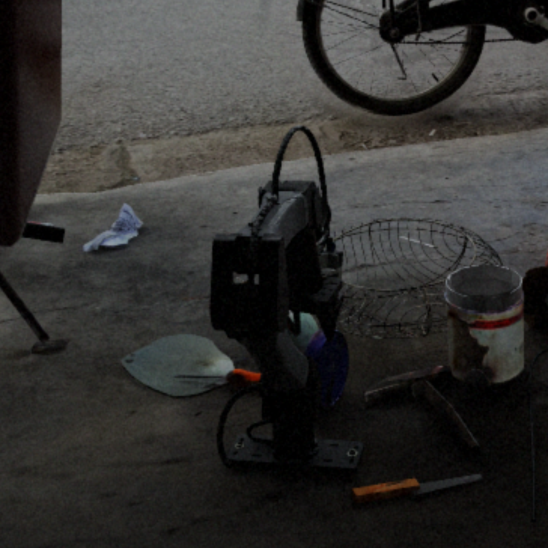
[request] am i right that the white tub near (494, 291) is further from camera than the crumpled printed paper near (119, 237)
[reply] No
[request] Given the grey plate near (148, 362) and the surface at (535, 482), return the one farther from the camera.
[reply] grey plate near (148, 362)
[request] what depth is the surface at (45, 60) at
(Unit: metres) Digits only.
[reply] 1.67
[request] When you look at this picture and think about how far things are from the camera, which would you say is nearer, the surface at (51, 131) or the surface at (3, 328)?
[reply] surface at (51, 131)
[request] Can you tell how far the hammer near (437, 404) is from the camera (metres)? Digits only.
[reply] 1.92
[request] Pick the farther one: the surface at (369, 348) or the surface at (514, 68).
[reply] surface at (514, 68)
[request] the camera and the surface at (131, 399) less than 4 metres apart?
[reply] Yes
